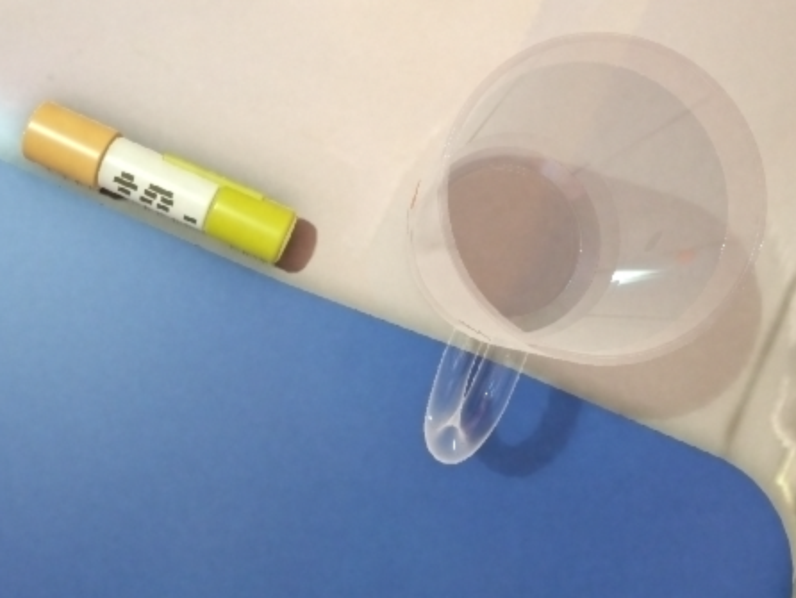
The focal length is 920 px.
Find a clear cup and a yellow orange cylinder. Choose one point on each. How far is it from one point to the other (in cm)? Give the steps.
Clear cup: pixel (614, 207), depth ≈ 22.9 cm
Yellow orange cylinder: pixel (106, 149), depth ≈ 30.4 cm
Difference across the image ≈ 15.0 cm
Depth difference = 30.4 - 22.9 = 7.5 cm
Total distance = √(difference across the image² + depth difference²) = √(15.0² + 7.5²) = 16.8 cm
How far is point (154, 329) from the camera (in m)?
0.317
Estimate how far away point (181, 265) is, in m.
0.319
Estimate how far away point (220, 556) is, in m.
0.313
